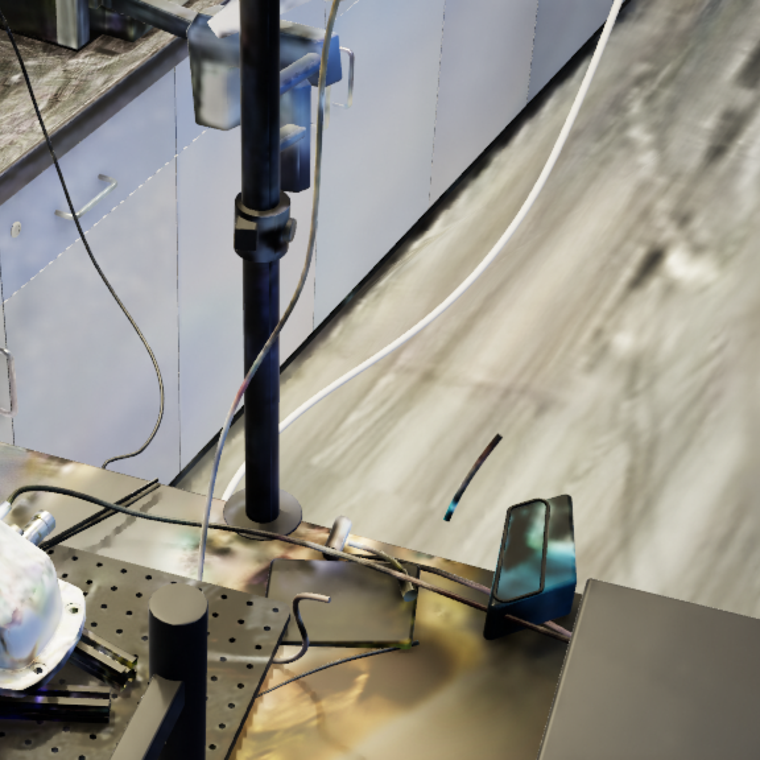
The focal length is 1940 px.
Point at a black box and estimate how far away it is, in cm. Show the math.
Pixel: (545, 540)
Opposite edges: (497, 560), (576, 576)
Size in pixels = √((576 - 497)² + (576 - 560)²) = 81 px
Real size ≈ 7.3 cm
Distance from the camera = focal length · real size / size in pixels = 1940 · 7.3 / 81 = 174.8 cm
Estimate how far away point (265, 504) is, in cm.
191.5
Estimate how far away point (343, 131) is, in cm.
322.9
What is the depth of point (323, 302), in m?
3.39
